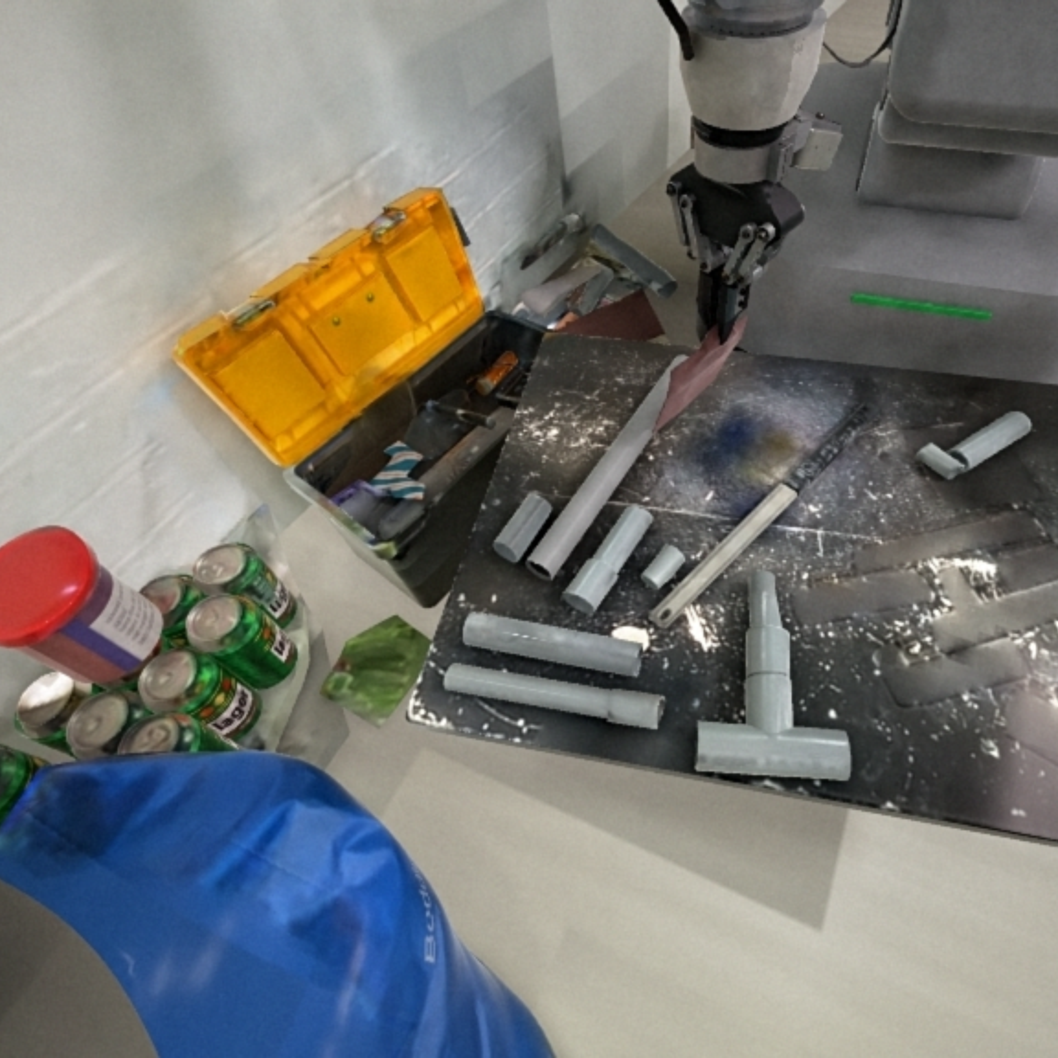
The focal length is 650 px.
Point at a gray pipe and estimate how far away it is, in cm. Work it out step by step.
Pixel: (594, 588)
Opposite edges: (574, 607), (644, 508)
Span in the image = sqrt((644 - 574)**2 + (607 - 508)**2) = 121 px
True span ~ 10.6 cm
Distance = focal length * true span / span in the image = 650 * 10.6 / 121 = 56.9 cm
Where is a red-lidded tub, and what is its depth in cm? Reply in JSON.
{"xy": [101, 625], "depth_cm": 56.8}
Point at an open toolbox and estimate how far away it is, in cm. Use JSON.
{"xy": [408, 283], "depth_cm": 80.2}
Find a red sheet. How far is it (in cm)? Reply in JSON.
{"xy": [711, 360], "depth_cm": 53.9}
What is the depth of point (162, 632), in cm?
65.6
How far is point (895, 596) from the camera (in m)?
0.542
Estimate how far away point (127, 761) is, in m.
0.513
